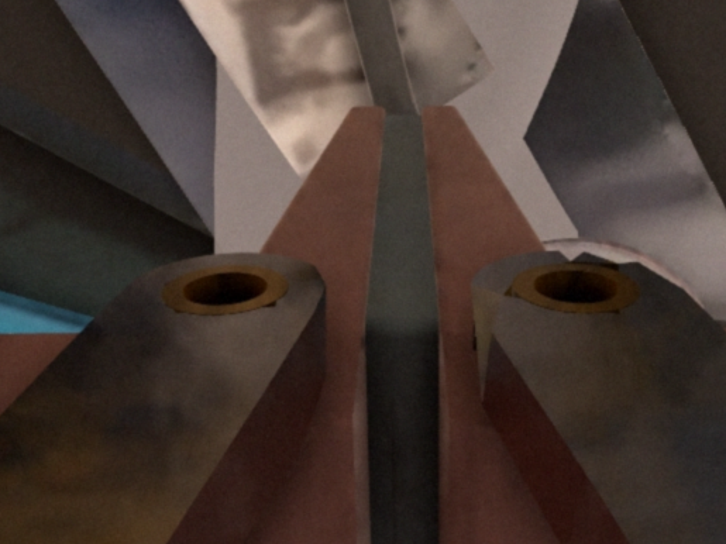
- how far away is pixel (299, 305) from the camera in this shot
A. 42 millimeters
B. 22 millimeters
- A
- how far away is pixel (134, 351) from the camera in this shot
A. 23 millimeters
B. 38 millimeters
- B
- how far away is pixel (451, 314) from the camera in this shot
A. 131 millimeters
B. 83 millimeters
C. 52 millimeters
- C
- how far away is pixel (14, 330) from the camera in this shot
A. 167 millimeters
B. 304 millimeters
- A
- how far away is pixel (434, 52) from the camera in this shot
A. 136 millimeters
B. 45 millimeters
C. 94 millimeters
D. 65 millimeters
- A
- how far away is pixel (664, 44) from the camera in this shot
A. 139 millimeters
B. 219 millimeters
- A
